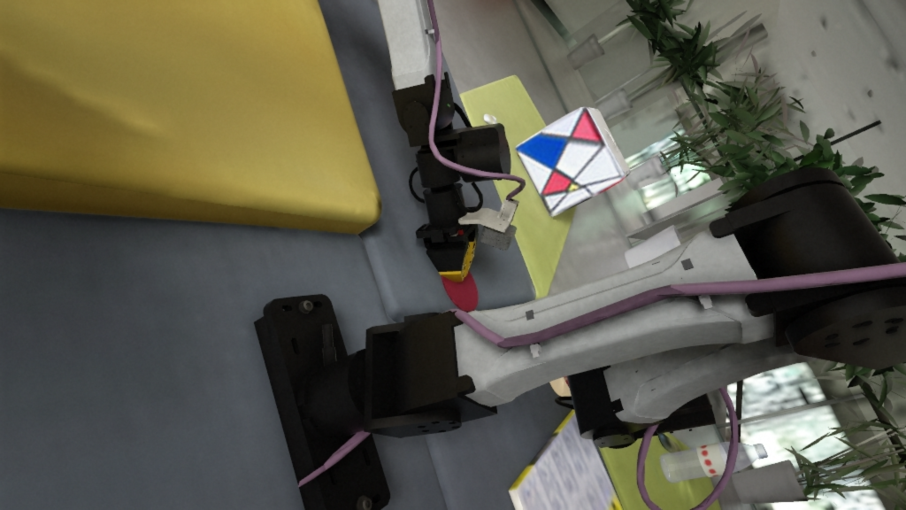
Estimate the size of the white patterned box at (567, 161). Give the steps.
Actual span ~ 24.2 cm
Edge pixels: (531, 181), (613, 138)
Span in pixels = sqrt((613 - 531)**2 + (181 - 138)**2) = 93 px
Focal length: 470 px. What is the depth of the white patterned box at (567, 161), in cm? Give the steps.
Distance from the camera = focal length * actual span / span in pixels = 470 * 24.2 / 93 = 122.3 cm
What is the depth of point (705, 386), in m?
0.375
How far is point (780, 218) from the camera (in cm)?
26.5
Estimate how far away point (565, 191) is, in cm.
120.1
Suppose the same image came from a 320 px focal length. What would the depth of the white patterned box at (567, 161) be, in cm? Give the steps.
Distance from the camera = focal length * actual span / span in pixels = 320 * 24.2 / 93 = 83.3 cm
